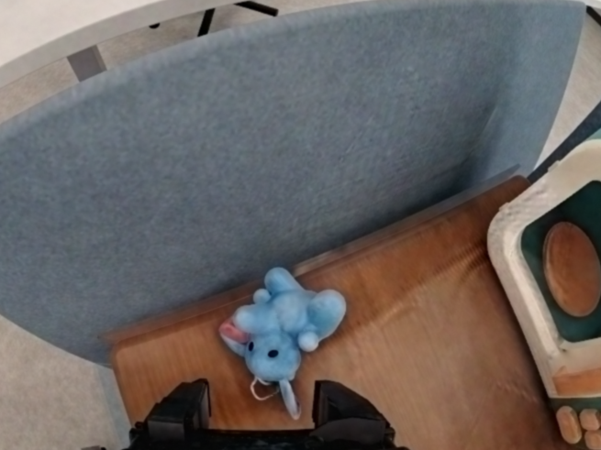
Going 0.063 meters along the direction the fingers point: short of the blue elephant at pixel <306, 317> still?
Answer: no
gripper to the blue elephant at pixel <306, 317>: go left or go right?
Answer: right
Does the extended centerline of the gripper come within 0.047 meters of the spot at <214, 199>?
Answer: no
tool tip to the spot at <416, 164>, distance please
Use meters. Digits only.
Answer: 0.193
sideways move needed to align with the spot at <315, 117> in meters?
Answer: 0.027 right
up or down, gripper frame, gripper line to the blue elephant at pixel <306, 317>, how far
Use meters.
Answer: 0.031 up
